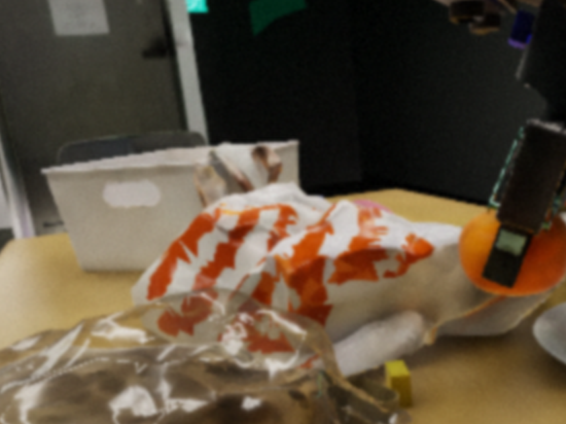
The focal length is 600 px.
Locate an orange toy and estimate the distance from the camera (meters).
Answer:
(550, 260), 0.360 meters

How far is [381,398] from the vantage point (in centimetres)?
39.6

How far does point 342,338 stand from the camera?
0.491m

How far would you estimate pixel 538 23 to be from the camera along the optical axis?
0.353 meters

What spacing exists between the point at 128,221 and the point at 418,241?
554 mm

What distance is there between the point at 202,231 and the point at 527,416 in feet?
1.107

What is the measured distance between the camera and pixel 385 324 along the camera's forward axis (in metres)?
0.484

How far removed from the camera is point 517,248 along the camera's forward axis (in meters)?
0.345

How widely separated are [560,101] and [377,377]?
25.5 cm

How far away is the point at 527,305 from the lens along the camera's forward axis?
0.517 m

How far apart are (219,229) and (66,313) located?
0.300 meters

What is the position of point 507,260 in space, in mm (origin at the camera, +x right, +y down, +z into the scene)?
(141, 30, 361)

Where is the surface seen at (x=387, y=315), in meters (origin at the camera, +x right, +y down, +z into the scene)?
(0.088, 0.087, 0.488)

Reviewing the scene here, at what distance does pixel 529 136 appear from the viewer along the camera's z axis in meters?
0.316

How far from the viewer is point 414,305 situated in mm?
485
